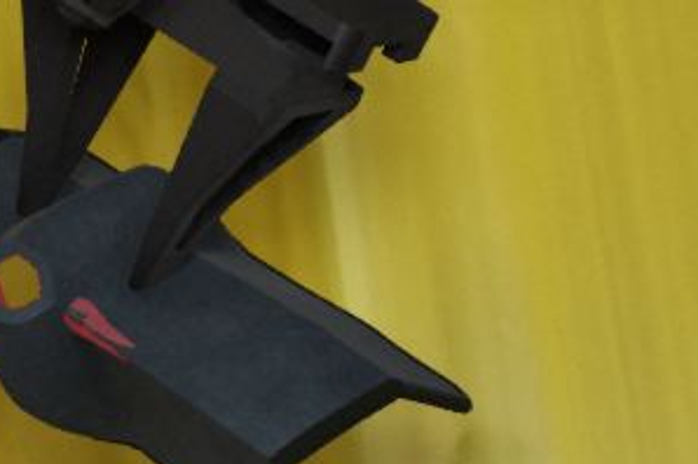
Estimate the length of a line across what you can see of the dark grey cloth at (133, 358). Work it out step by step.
True size: about 7.5 cm
Edge pixels: (81, 435), (223, 225)
Size in the image = sqrt((223 - 81)^2 + (435 - 225)^2) = 254 px
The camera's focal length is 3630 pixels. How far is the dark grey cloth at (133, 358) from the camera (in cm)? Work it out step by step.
Distance = focal length * true size / size in the image = 3630 * 7.5 / 254 = 107.2 cm
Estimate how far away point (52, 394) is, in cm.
101.8
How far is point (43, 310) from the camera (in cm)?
96.8
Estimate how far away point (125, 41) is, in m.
1.007
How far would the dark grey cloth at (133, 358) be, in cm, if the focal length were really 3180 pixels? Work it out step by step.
Distance = focal length * true size / size in the image = 3180 * 7.5 / 254 = 93.9 cm
